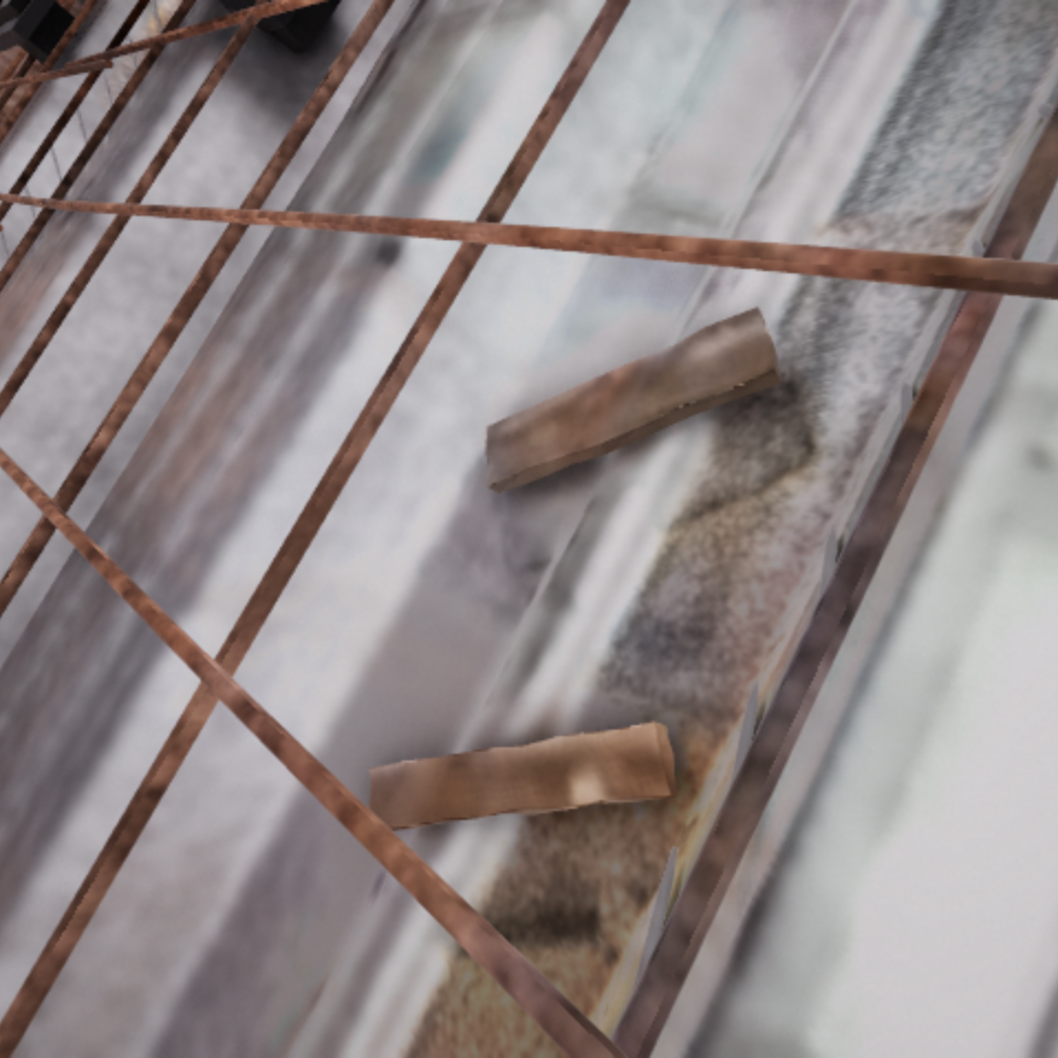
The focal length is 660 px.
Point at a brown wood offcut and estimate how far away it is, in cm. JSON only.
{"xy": [735, 366], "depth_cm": 20.9}
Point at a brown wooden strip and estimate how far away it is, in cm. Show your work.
Location: (618, 772)
Edges: (517, 747), (525, 812)
Apparent size = √((525 - 517)² + (812 - 747)²) = 65 px
True size ≈ 1.8 cm
Distance from the camera = focal length · true size / apparent size = 660 · 1.8 / 65 = 18.3 cm
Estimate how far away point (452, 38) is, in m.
0.297
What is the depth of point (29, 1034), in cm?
22.9
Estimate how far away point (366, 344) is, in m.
0.252
